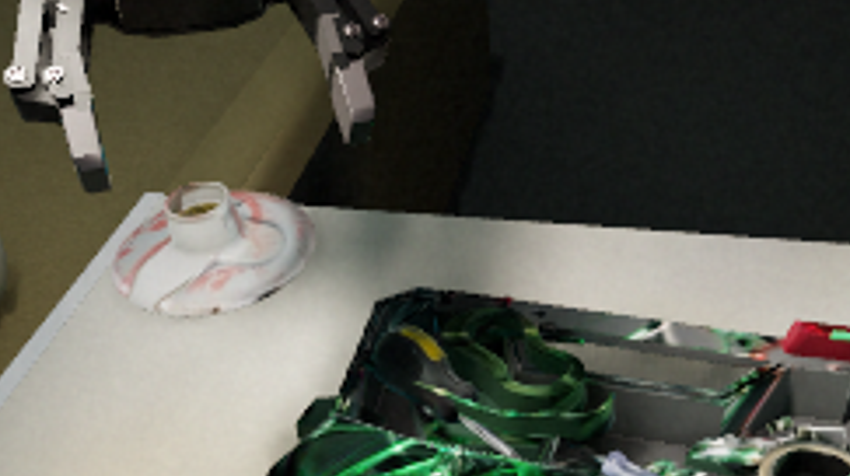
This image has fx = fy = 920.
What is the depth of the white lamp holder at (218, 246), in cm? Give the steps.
True size ≈ 13.3 cm
Opposite edges: (118, 250), (313, 250)
Size in the image = 313 - 118 = 195 px
Distance = focal length · true size / size in the image = 920 · 13.3 / 195 = 62.7 cm
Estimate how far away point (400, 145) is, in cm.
146.9
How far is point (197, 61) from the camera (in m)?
1.092
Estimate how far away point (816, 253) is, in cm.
59.8
